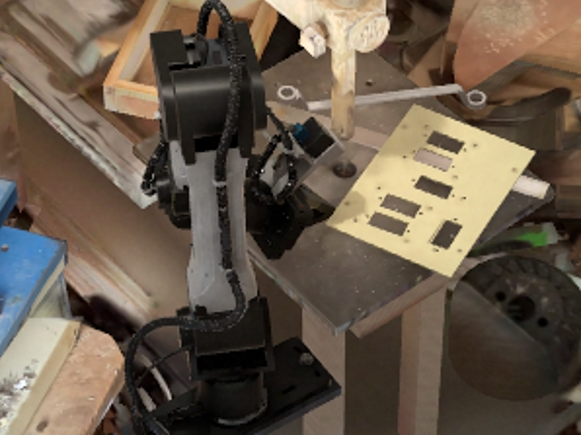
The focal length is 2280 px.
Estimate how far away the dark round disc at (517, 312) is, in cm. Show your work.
Actual size: about 19.0 cm
Edges: (510, 401), (522, 255)
Apparent size = sqrt((522 - 510)^2 + (401 - 255)^2) = 146 px
Depth = focal length * actual size / apparent size = 2280 * 19.0 / 146 = 296.7 cm
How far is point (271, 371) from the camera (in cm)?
228.6
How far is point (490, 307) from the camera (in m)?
2.896
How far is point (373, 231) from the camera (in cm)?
244.5
